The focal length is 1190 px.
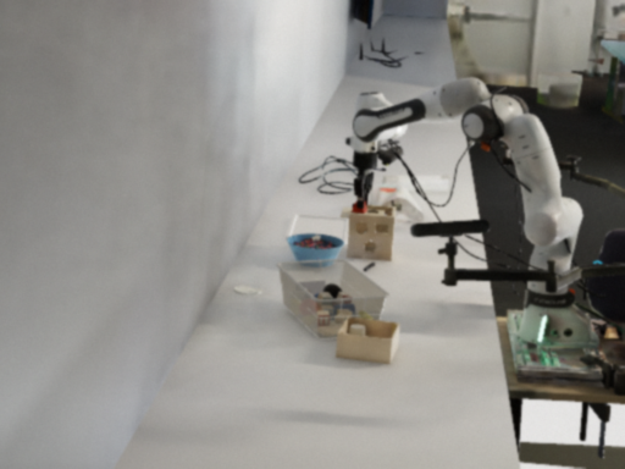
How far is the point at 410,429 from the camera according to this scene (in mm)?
2460

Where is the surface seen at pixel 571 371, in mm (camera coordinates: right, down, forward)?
(672, 356, 3073)

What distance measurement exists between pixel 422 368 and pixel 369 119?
924 mm

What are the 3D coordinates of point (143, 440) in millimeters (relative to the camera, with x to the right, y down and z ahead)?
(-333, 406, 2339)

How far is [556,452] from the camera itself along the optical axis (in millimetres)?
4900

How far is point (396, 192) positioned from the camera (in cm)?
415.5

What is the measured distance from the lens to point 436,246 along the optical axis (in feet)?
12.74

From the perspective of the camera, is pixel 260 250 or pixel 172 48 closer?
pixel 172 48

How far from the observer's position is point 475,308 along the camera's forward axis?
10.724ft

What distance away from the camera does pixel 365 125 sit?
345.8 cm

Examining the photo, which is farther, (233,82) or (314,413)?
(233,82)

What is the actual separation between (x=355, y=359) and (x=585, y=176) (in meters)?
1.42

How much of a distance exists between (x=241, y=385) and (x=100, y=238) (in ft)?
2.47

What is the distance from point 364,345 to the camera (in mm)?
2816

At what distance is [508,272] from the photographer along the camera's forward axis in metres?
2.65

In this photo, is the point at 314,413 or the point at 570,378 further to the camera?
the point at 570,378

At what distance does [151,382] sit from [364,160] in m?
1.33

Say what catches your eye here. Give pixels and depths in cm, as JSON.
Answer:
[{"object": "small open wooden box", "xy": [376, 335], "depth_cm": 294.0}, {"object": "clear plastic bin", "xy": [305, 272], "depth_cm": 321.9}, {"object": "wooden shape sorter box", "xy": [380, 233], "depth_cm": 365.8}]
